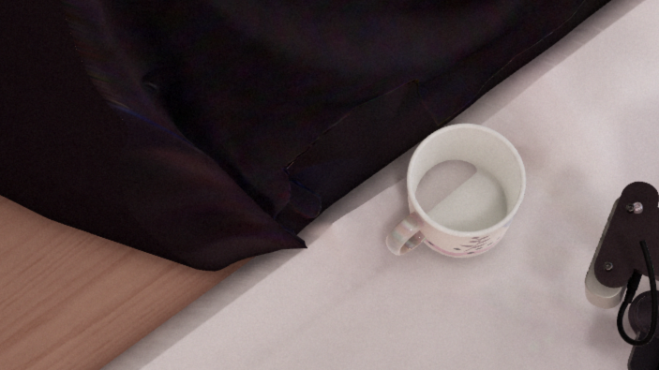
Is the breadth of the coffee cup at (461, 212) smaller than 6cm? no
